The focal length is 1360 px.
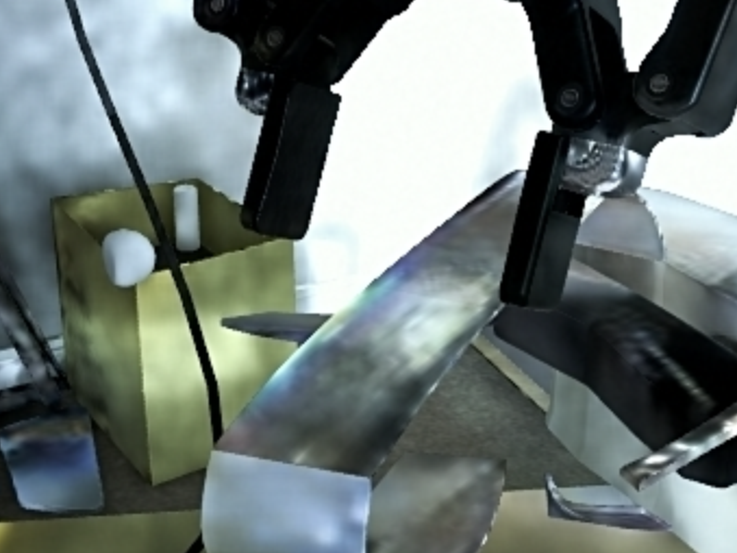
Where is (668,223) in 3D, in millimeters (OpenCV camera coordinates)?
(98, -17, 441)

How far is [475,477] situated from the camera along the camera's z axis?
1.263ft

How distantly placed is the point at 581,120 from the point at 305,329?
0.15 meters

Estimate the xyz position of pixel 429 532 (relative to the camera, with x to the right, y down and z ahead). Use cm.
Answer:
(1.6, 6.8, 36.7)

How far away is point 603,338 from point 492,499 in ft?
0.18

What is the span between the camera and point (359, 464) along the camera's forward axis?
11.49 inches

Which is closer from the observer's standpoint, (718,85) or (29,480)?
(718,85)

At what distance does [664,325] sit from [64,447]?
1616 millimetres

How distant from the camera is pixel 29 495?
179.8 cm

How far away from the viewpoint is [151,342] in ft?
5.76

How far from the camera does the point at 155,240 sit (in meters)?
2.04

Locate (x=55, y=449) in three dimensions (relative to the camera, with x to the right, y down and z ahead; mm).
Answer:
(-431, 238, 1902)

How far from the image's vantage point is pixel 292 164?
1.072ft

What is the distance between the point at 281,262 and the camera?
183.9 cm

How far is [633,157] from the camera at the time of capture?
0.28m

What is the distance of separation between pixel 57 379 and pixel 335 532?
1.81 m

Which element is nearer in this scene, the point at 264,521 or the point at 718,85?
the point at 718,85

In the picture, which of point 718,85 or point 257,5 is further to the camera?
point 257,5

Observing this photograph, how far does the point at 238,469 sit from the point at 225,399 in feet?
5.16

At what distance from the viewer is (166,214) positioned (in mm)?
2036

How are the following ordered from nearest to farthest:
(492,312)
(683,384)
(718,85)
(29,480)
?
(718,85)
(492,312)
(683,384)
(29,480)

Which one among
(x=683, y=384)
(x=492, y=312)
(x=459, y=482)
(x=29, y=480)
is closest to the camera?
(x=492, y=312)

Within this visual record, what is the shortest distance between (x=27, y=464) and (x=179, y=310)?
0.32 metres
